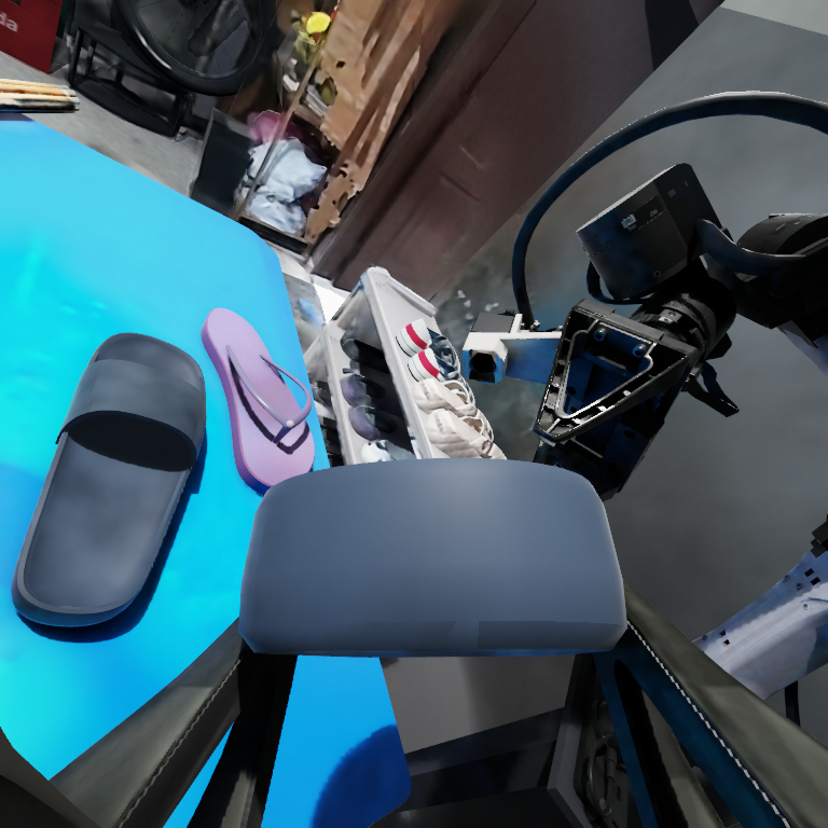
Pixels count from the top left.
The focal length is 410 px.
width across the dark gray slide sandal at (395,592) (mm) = 29
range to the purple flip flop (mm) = 447
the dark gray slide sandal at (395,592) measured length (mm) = 58
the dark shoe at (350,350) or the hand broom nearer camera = hand broom
